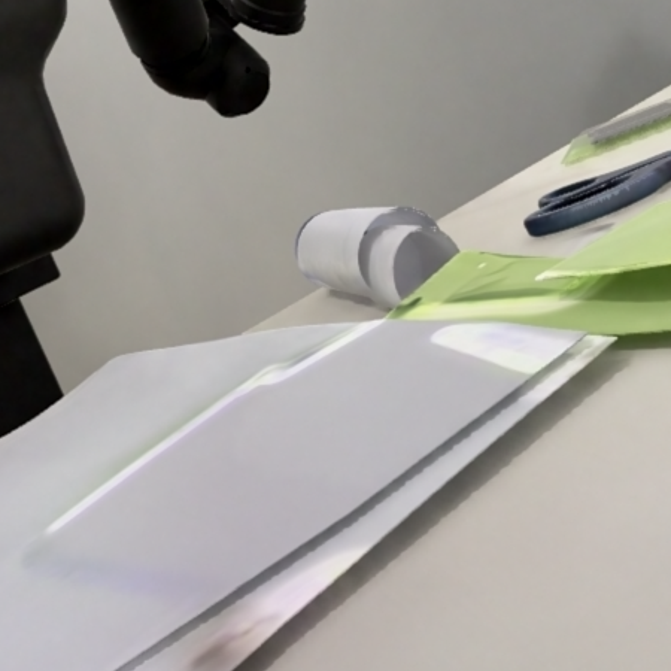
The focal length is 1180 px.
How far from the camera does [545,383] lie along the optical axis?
0.388m

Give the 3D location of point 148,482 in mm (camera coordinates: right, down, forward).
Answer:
(-71, 55, 447)

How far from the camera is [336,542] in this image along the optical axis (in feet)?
1.099

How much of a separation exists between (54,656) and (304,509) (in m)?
0.083

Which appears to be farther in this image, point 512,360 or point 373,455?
point 512,360

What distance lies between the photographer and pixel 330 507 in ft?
1.156

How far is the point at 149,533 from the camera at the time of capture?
39.5 cm

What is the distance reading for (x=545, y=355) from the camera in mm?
403

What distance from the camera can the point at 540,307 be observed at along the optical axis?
1.521ft

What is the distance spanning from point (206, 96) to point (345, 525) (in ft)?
3.108

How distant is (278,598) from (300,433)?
0.117m

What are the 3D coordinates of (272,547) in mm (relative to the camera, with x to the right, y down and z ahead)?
(-18, 61, 342)

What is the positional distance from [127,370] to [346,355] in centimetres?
20.3

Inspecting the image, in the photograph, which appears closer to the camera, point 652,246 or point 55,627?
point 55,627

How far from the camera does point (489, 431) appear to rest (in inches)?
14.44

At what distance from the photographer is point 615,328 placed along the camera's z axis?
41.4 cm

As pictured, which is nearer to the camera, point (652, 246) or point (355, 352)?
point (652, 246)
